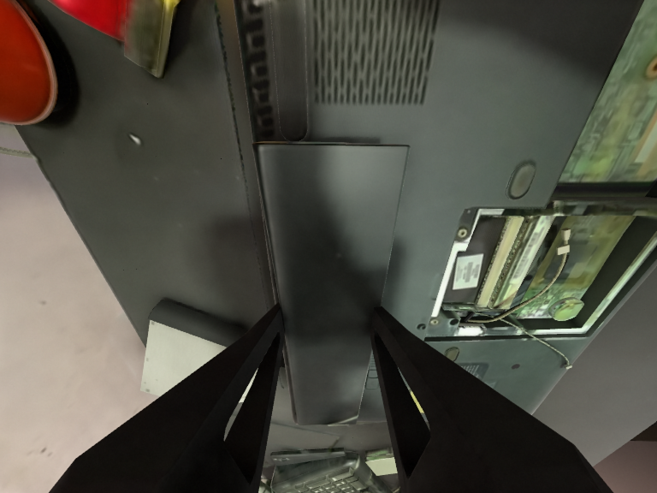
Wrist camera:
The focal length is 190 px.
- spatial distance the thin cream antenna wire at pixel (x=564, y=232) to the dark grey rectangular panel at pixel (x=325, y=261) (centimetres): 13.5
- spatial distance pixel (x=393, y=139) to pixel (x=261, y=49) (centimetres): 6.2
- spatial distance pixel (x=335, y=305) to pixel (x=617, y=97) (centimetres): 16.7
- spatial distance pixel (x=287, y=88) to pixel (x=593, y=93) (centimetres): 12.4
